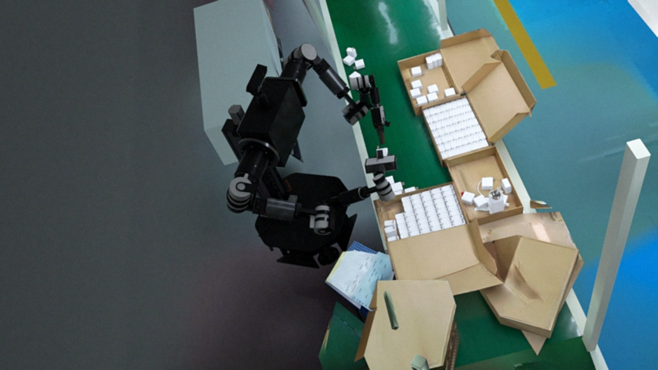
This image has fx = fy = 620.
Q: Which is closer to the camera if you compare the spot at (512, 304) and the spot at (382, 117)?
A: the spot at (512, 304)
Q: What's the range from the camera to the spot at (282, 88)? [cm]
A: 291 centimetres
Q: I wonder if the spot at (433, 359) is further away from the camera than the white bottle located at (496, 197). Return a boolean.
A: false
Q: Looking at this photo, what's the depth of the open cardboard box located at (499, 98)? [cm]
A: 303 centimetres
Q: depth from camera for the spot at (287, 232)
[cm]
A: 352 centimetres
Q: distance from camera to the spot at (454, 124)? [cm]
A: 314 centimetres
Q: What's the camera's distance to the spot at (326, 225)? [cm]
A: 278 centimetres
Q: I need the actual distance from the open cardboard box located at (499, 98) to the white bottle located at (496, 197), not the on-screen one. [cm]
A: 60 centimetres
